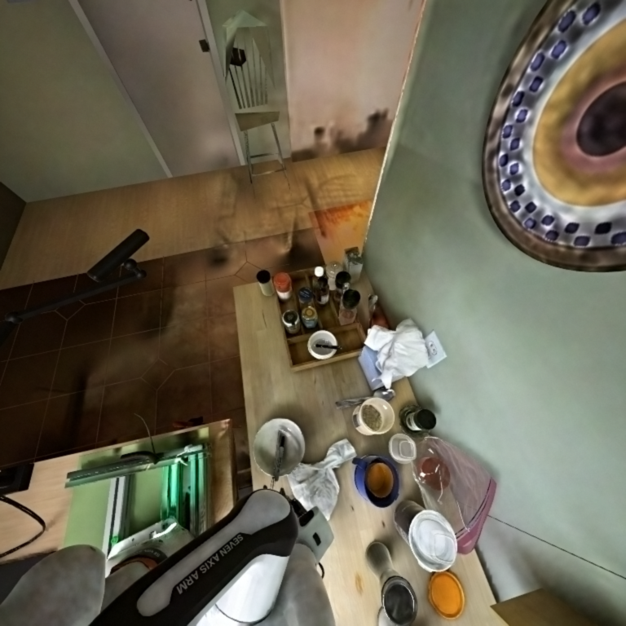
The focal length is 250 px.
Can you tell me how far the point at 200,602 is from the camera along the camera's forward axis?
232 mm

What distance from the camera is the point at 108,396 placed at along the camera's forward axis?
5.506ft

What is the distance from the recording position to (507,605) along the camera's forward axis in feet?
1.437

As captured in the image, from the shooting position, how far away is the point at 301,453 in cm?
68.9

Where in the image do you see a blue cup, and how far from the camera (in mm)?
(359, 470), 628 mm

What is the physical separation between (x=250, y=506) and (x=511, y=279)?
1.639 feet

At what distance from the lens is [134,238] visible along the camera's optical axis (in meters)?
0.667

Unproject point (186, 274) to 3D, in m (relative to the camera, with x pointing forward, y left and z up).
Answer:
(2.117, 1.076, 0.329)

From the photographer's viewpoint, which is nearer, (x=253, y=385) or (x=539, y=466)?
(x=539, y=466)

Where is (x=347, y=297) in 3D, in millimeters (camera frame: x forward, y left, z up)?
(737, -102, 47)

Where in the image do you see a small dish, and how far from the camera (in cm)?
(403, 411), 74.2 cm

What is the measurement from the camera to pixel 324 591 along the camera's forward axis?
1.176ft

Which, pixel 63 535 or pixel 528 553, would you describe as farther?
pixel 63 535

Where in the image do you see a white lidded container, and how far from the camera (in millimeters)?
(434, 537), 472 millimeters

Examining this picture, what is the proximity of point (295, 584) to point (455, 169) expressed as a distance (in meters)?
0.689

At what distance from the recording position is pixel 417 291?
642 millimetres

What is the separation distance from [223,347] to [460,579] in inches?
64.05

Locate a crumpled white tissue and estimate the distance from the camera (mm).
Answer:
(407,342), 638 mm

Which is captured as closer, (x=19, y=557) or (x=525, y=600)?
(x=525, y=600)

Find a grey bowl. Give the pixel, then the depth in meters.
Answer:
(267, 461), 0.696 meters

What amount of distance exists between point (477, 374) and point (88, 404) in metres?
2.212

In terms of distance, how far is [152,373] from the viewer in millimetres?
1742
